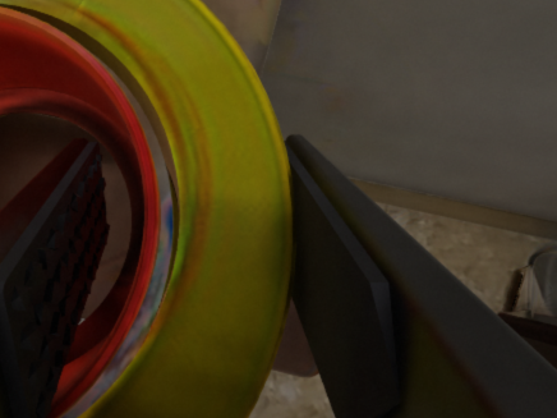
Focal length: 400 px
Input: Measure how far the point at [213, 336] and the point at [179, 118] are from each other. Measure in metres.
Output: About 0.039m apart.
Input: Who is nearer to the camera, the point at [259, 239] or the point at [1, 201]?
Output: The point at [259, 239] is nearer.
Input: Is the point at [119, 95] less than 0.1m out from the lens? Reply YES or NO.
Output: YES.
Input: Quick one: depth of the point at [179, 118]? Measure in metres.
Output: I'd say 0.070m.
